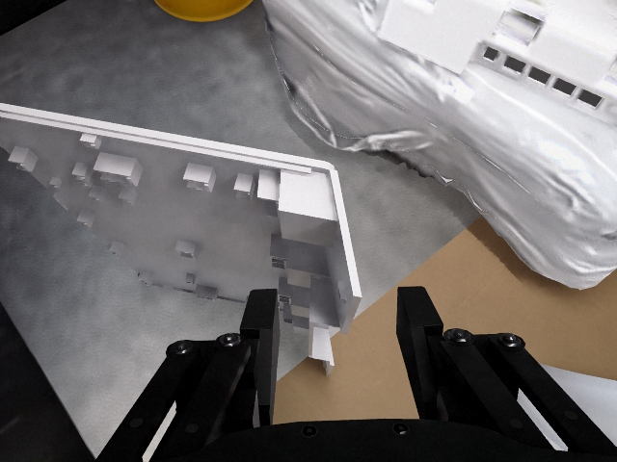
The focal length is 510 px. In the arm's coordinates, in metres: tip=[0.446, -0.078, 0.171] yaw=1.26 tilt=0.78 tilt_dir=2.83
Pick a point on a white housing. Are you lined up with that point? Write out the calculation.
White housing: pixel (189, 212)
Spot straight below the gripper: (319, 385)
Gap right in the picture: about -0.060 m
Gap up in the picture: about 0.060 m
Picture right, in the arm's axes = (cos(yaw), sin(yaw)) = (cos(1.26), sin(1.26)) = (0.306, 0.952)
Picture up, in the arm's axes = (-sin(yaw), cos(yaw)) = (-0.952, 0.306)
Move = gap right * picture right + gap up * picture up = -0.060 * (0.306, 0.952) + 0.060 * (-0.952, 0.306) = (-0.075, -0.039) m
Target = tip + move = (0.446, -0.078) + (-0.075, -0.039) = (0.371, -0.117) m
Distance to move = sqrt((-0.075)^2 + (-0.039)^2) = 0.085 m
Lined up (within 0.02 m)? 0.085 >= 0.02, so no
